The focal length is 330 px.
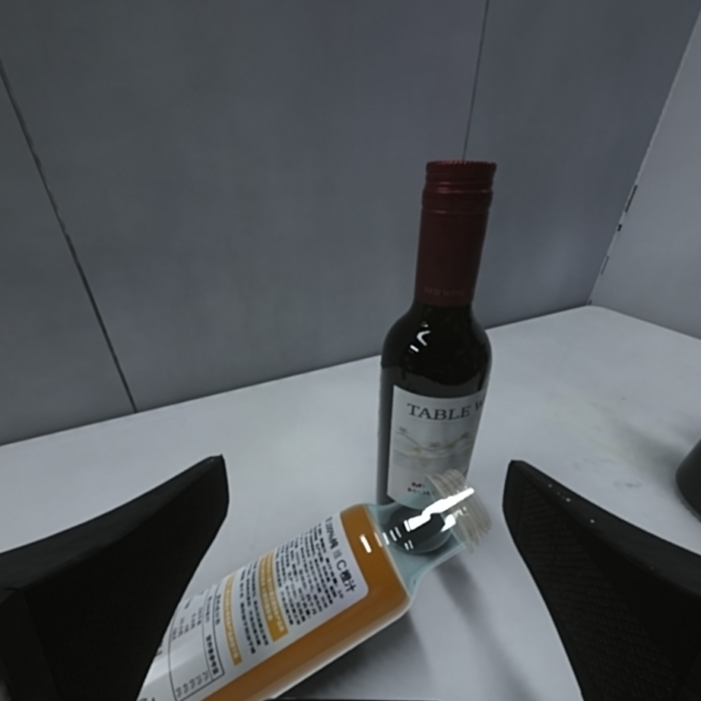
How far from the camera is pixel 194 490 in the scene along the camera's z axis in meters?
0.099

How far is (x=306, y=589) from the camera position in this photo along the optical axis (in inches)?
5.43

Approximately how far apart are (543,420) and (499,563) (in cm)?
18.5

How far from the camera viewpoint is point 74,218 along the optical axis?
28.6 cm

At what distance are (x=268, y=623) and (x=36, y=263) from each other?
32.7 cm

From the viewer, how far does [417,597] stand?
0.669 feet

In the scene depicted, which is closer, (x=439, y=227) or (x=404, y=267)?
(x=439, y=227)

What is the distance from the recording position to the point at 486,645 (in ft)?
0.595

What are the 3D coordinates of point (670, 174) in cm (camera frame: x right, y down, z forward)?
(52.8, -28.9, 53.3)

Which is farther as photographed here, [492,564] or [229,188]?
[229,188]

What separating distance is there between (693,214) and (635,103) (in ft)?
0.649

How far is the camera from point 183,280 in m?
0.338

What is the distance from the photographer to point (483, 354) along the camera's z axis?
0.161 metres

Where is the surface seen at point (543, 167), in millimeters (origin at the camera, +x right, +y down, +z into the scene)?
(274, -258, 467)

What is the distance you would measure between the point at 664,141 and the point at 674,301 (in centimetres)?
26.3

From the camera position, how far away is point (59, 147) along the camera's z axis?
0.870 feet

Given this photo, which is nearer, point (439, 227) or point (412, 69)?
point (439, 227)
